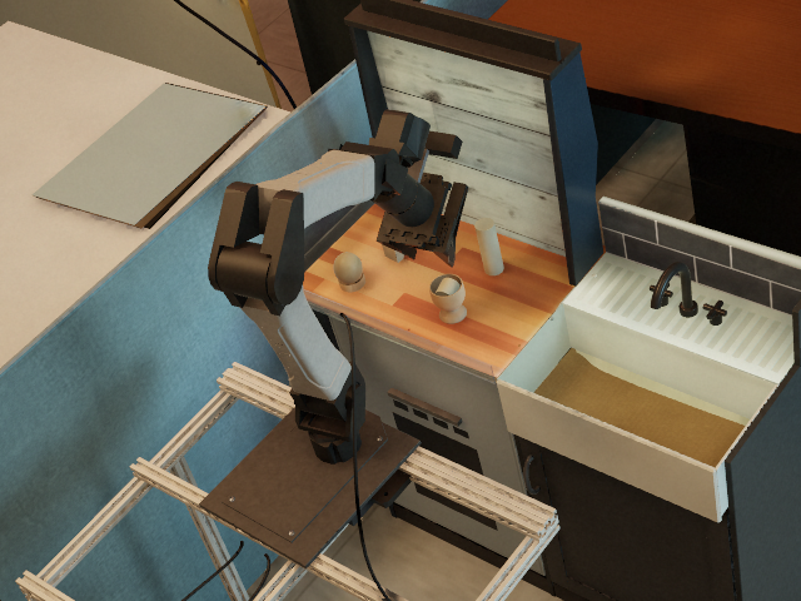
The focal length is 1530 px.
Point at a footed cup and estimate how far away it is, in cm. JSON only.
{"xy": [449, 309], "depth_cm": 216.3}
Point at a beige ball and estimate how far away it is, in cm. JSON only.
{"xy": [349, 271], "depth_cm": 224.9}
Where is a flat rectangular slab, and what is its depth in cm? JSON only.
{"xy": [114, 168], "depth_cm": 232.1}
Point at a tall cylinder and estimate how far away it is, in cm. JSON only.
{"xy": [491, 242], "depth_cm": 219.7}
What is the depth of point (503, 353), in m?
2.12
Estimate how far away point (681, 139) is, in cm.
322.6
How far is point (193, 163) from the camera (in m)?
2.29
